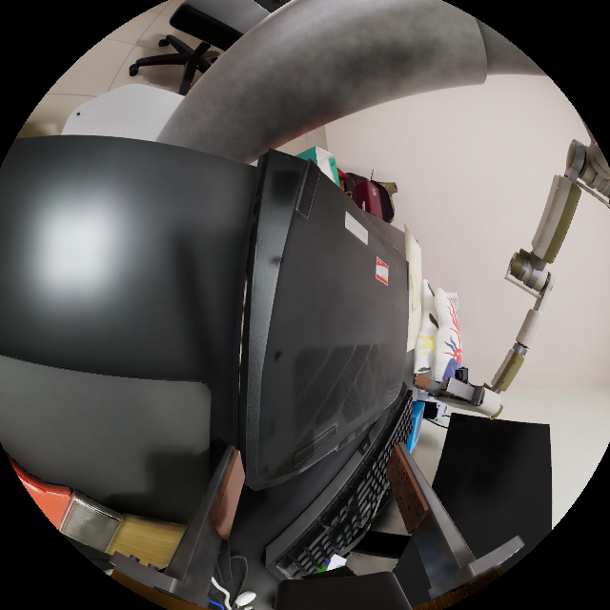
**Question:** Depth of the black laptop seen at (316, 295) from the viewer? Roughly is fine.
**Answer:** 16 cm.

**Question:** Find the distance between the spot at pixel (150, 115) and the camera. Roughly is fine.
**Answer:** 33 cm.

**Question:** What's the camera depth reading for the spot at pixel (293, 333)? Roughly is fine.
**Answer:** 14 cm.

